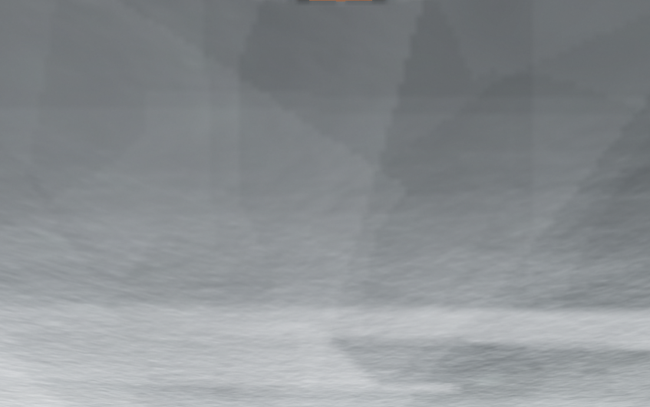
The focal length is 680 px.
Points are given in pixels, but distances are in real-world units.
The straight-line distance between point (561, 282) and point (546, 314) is 0.4 centimeters.
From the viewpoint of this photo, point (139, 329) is 3.9 centimeters away.
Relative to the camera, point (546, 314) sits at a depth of 3.7 centimeters.
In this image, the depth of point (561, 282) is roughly 3.3 centimeters.
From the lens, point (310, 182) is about 2.5 centimeters away.
